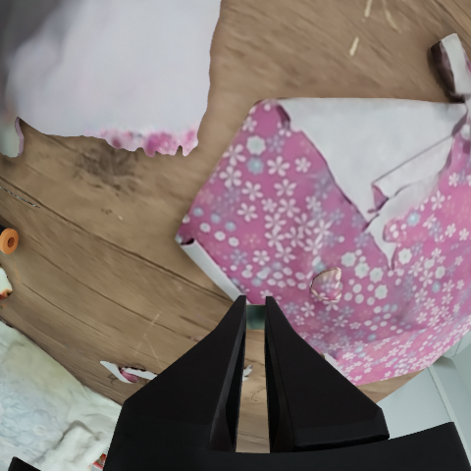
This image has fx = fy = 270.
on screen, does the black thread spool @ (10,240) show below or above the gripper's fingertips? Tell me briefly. In the 2D image, the black thread spool @ (10,240) is above the gripper's fingertips.
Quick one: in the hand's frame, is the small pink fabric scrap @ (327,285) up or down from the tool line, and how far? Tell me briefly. It's 0.013 m down in the gripper's frame.
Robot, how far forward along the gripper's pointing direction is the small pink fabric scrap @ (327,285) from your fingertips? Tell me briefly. Roughly 0.029 m ahead of the tips.
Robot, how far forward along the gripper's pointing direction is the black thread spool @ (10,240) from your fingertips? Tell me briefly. Roughly 0.029 m ahead of the tips.
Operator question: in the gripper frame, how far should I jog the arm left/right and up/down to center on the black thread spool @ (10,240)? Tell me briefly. Shift 0.186 m left and 0.016 m up.
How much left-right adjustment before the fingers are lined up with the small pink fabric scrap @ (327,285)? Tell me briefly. 0.040 m right, more or less.
